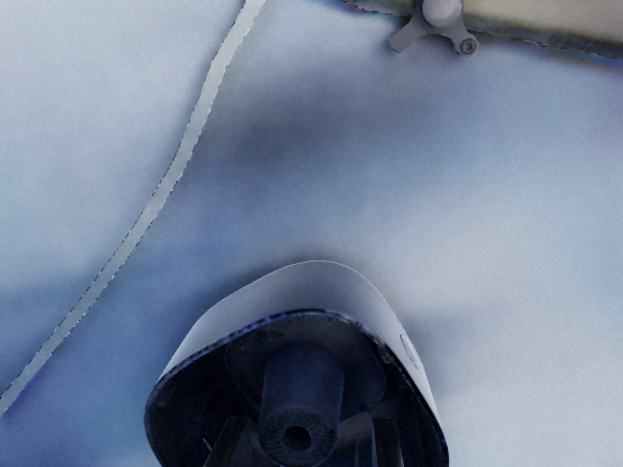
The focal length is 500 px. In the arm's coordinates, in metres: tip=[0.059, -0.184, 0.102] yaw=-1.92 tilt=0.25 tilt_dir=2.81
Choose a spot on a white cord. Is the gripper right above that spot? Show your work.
White cord: at (194, 123)
Where the gripper would land: (314, 414)
Offset right in the image ≈ -0.037 m
Offset up in the image ≈ 0.097 m
Image right, in the arm's axes = (cos(yaw), sin(yaw)) = (cos(-1.92), sin(-1.92)) = (-0.342, -0.940)
Image up, in the arm's axes = (-sin(yaw), cos(yaw)) = (0.940, -0.342)
Move = offset right × image right + offset up × image up = -0.037 × (-0.342, -0.940) + 0.097 × (0.940, -0.342) = (0.104, 0.002) m
Target = tip + move = (0.059, -0.184) + (0.104, 0.002) = (0.163, -0.182) m
Distance to move = √(0.104² + 0.002²) = 0.104 m
Lined up (within 0.02 m)? 0.104 ≥ 0.02, so no
